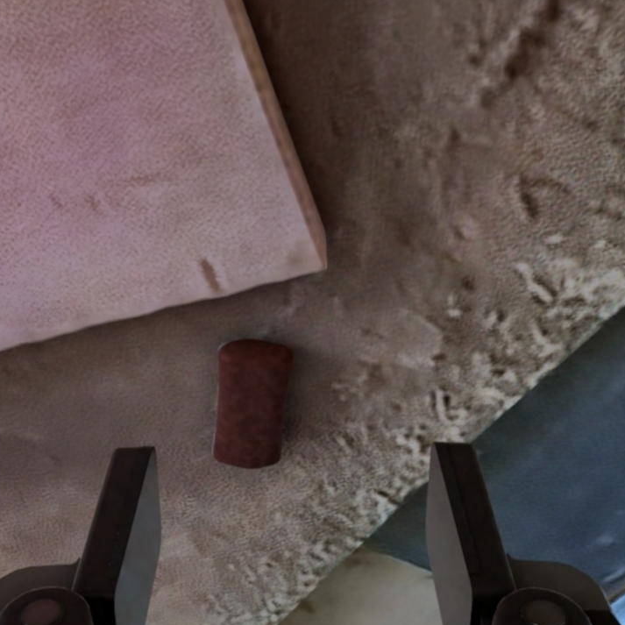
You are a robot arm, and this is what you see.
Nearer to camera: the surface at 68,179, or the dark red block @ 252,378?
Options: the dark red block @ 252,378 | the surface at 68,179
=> the surface at 68,179
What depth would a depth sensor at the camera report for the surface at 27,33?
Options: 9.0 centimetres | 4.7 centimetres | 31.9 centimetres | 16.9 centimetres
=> 16.9 centimetres
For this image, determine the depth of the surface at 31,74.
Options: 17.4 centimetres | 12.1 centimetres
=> 17.4 centimetres
